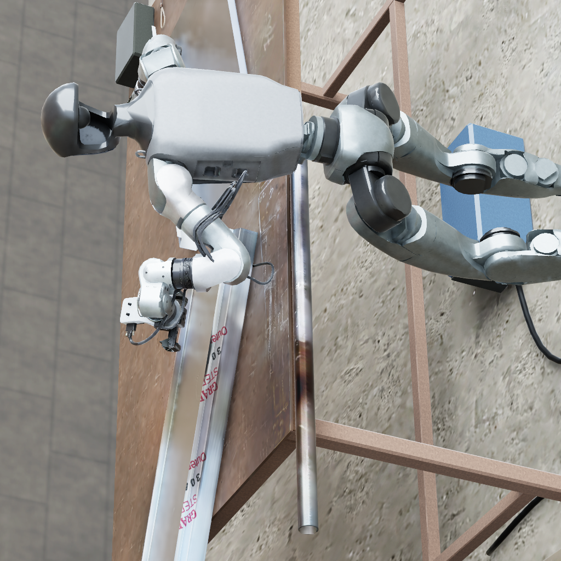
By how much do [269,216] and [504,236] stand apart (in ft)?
1.550

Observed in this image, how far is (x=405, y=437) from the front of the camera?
4.933 metres

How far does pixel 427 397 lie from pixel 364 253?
3.183 ft

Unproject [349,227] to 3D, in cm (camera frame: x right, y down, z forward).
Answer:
(18.7, -14.3, 554.5)

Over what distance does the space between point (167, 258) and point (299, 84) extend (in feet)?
2.028

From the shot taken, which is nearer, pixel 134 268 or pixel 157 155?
pixel 157 155

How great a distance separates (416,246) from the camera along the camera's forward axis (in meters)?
3.902

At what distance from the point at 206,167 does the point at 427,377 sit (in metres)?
0.964

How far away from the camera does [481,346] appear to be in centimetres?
470.5

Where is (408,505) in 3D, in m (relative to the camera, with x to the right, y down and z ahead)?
(0.304, 0.531, 4.830)

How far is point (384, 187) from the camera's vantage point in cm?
381.5

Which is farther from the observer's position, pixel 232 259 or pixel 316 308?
pixel 316 308

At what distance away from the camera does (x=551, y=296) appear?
14.679 feet

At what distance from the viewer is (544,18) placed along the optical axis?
190.41 inches

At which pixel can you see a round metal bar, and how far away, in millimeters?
(305,413), 3711 millimeters

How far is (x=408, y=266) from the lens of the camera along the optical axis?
471.4 centimetres

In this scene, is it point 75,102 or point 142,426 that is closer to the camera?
point 75,102

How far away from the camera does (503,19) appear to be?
5023mm
